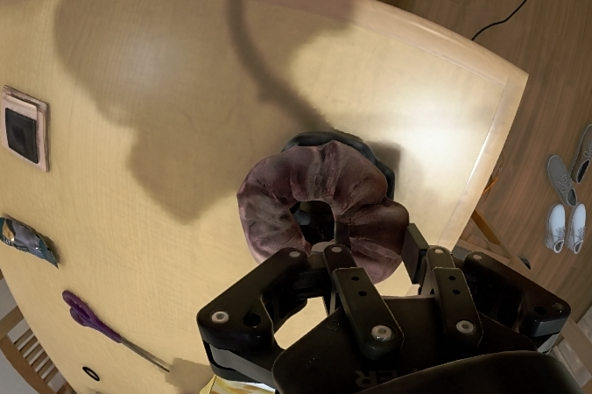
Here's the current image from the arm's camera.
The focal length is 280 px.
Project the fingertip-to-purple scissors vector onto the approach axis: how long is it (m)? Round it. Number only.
0.06
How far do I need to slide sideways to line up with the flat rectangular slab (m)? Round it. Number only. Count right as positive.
-0.37
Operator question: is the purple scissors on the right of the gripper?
No
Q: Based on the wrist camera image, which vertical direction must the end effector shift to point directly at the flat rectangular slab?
up
